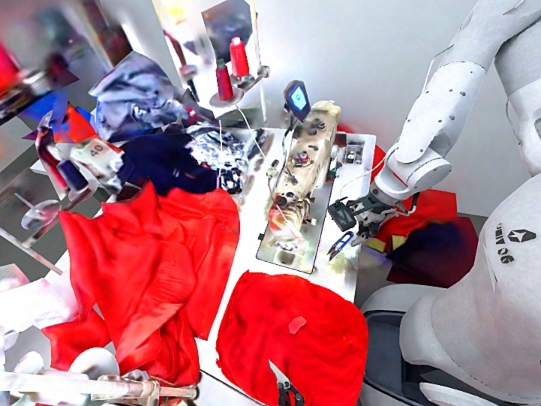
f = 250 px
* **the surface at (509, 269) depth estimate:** 0.410m
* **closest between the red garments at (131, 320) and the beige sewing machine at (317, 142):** The red garments
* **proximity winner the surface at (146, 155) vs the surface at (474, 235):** The surface at (146, 155)
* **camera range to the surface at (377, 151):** 1.369m
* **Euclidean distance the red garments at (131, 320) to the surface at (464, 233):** 1.423m
